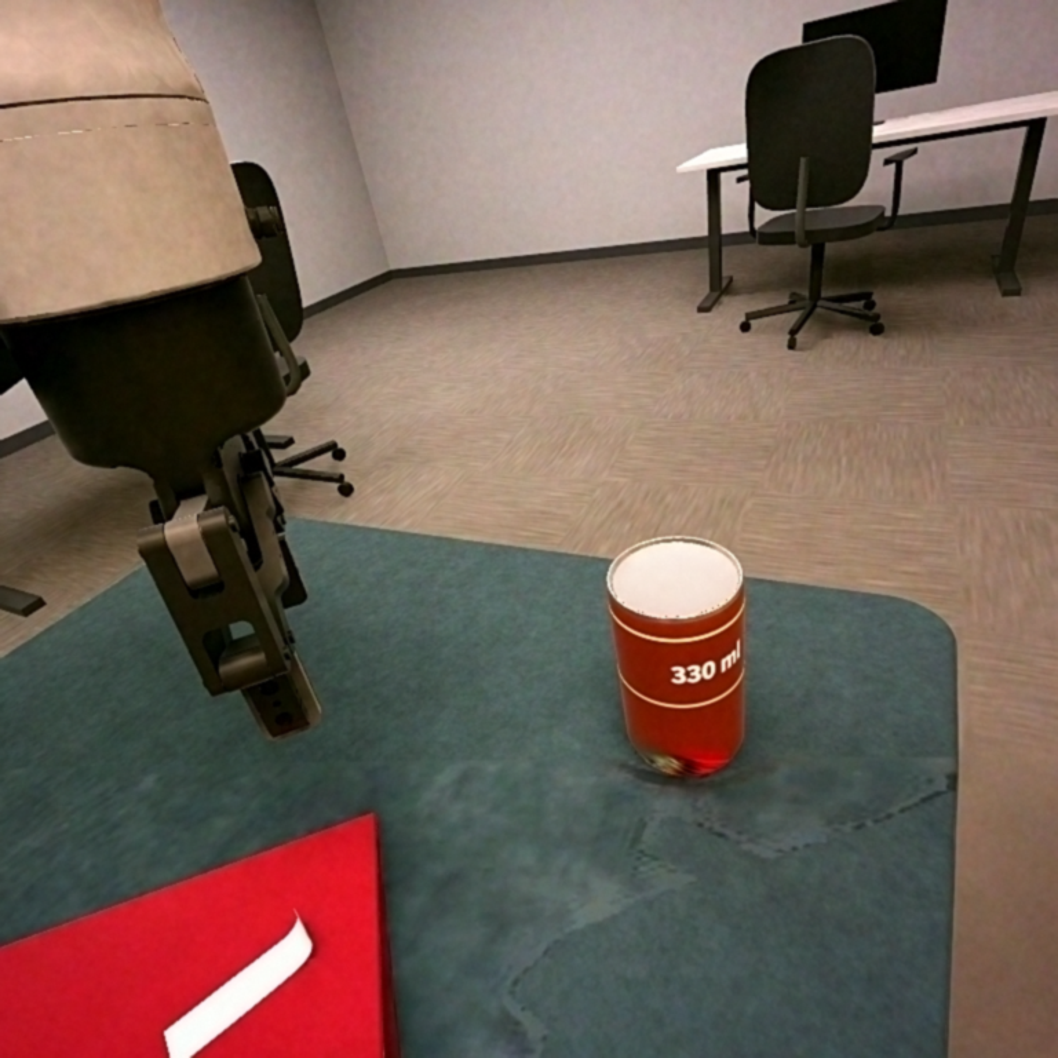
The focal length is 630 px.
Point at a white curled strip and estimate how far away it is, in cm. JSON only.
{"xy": [281, 959], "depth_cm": 28.3}
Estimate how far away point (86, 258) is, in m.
0.166
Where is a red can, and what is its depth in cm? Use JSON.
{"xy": [701, 689], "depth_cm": 30.5}
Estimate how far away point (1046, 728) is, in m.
1.122
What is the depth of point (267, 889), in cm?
31.9
